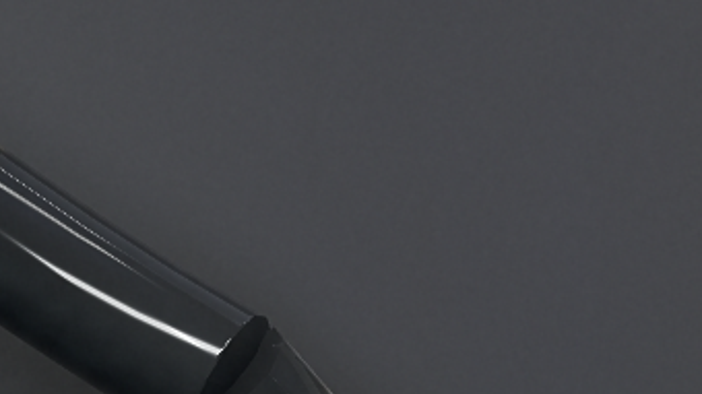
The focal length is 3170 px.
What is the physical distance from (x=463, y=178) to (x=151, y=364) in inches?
2.43

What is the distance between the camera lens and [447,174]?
0.347m

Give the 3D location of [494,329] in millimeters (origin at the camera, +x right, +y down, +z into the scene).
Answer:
(15, 14, 338)

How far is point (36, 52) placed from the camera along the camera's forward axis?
348 millimetres

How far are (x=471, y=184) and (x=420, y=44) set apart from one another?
19 millimetres

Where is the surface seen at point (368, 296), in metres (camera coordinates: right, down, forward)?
(0.002, 0.011, 0.338)

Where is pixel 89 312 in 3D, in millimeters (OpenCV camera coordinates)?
(-24, 11, 297)

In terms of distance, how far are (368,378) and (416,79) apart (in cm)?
3.8

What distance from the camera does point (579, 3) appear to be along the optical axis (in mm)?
361

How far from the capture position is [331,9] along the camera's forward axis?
356 mm

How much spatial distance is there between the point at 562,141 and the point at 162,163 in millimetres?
45

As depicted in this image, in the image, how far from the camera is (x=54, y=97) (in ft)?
1.134

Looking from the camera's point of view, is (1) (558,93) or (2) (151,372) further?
(1) (558,93)

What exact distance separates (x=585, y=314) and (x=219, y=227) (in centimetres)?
4.0

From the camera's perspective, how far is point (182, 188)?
1.121 feet

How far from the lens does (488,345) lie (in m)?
0.336

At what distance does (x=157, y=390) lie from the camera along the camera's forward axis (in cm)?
29.7

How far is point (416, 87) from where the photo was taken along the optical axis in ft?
1.156
